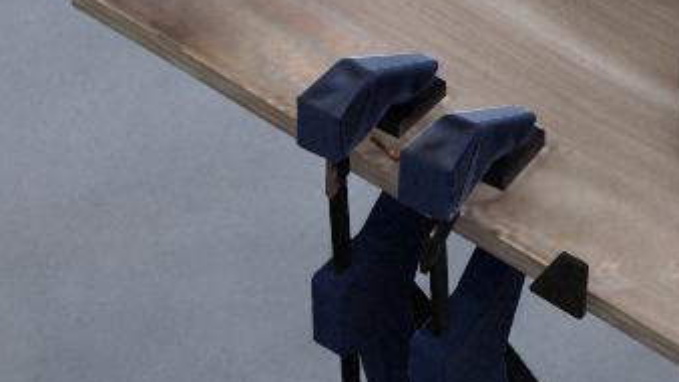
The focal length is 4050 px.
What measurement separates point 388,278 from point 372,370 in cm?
6.3

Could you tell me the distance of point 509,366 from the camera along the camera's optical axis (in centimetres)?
171.5

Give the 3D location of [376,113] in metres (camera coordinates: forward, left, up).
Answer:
(1.634, -0.015, 0.031)

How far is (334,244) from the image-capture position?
1.670 meters

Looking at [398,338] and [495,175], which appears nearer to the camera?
[495,175]

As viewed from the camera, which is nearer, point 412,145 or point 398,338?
point 412,145

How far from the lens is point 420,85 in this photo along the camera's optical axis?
1653 mm

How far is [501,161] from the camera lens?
162.9 cm

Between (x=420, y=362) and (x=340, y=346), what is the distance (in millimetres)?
52

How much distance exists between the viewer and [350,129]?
161.9cm

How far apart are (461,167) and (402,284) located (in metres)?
0.138

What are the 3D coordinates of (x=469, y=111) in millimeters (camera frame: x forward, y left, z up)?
(1611, -52, 32)

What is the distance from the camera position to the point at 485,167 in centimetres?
161.1

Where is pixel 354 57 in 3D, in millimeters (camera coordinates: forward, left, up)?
(1629, -6, 54)

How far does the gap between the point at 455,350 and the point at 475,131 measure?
4.24 inches

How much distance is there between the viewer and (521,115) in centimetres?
162.7

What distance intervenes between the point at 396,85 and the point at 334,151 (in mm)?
41

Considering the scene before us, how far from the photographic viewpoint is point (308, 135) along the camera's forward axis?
5.332 ft

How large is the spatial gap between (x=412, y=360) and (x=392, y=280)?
0.188ft

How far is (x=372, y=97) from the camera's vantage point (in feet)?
5.335

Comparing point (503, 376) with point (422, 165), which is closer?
point (422, 165)
